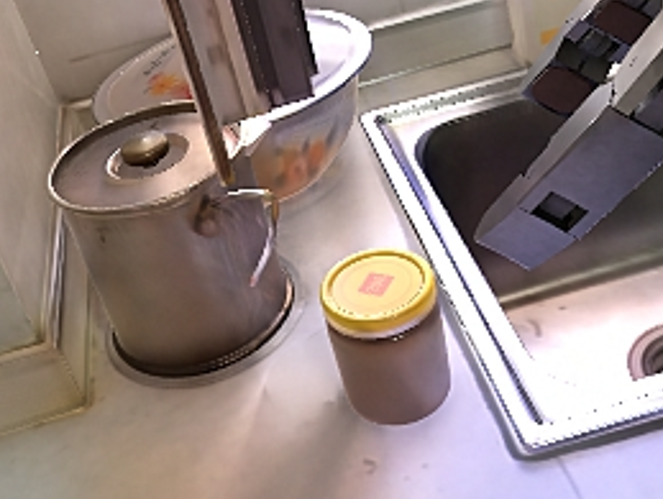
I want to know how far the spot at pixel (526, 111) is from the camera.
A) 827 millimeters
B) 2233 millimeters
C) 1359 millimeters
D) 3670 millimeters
A

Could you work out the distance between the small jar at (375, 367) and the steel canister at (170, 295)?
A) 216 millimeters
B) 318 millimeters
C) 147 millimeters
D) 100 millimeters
C

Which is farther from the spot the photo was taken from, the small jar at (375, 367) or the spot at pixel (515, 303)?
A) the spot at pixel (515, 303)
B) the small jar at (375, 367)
A

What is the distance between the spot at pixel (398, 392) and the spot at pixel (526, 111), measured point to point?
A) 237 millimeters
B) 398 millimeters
B

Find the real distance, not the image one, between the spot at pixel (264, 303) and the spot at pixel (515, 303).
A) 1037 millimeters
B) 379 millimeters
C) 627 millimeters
B

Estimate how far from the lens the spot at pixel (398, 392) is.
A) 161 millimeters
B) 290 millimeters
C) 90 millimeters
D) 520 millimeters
D

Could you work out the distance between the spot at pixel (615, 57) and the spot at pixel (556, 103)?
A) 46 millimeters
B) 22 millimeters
A

